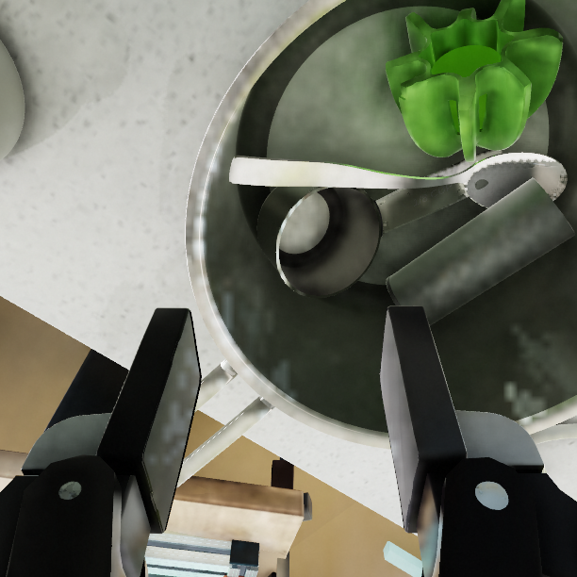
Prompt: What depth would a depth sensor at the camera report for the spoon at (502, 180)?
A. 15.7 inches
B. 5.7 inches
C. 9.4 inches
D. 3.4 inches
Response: C

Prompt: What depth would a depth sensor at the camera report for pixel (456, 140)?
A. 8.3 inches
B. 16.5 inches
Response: A

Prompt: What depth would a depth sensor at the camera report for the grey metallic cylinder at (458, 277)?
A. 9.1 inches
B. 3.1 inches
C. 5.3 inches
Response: A

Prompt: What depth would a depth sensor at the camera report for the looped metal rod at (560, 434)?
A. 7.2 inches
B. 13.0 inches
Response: B

